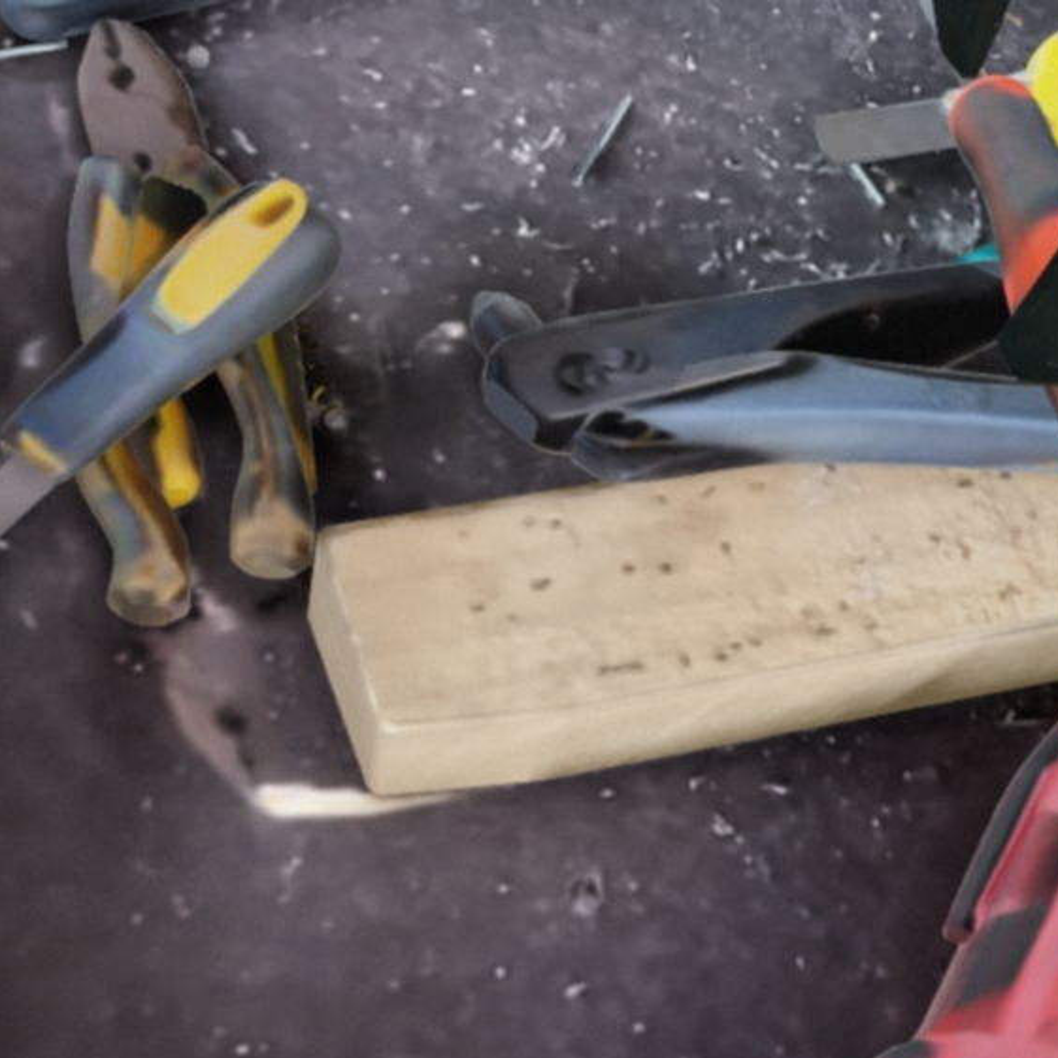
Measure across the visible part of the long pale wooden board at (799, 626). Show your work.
True size ≈ 6.8 cm
Opposite edges: (773, 465), (816, 727)
Apparent size = √((816 − 773)² + (727 − 465)²) = 266 px
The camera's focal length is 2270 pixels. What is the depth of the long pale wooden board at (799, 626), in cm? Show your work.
Distance = focal length × true size ÷ apparent size = 2270 × 6.8 ÷ 266 = 58.0 cm
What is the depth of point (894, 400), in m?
0.565
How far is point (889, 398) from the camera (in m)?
0.565
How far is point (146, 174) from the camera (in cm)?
65.0
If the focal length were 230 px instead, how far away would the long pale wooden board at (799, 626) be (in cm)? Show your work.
Distance = focal length × true size ÷ apparent size = 230 × 6.8 ÷ 266 = 5.9 cm
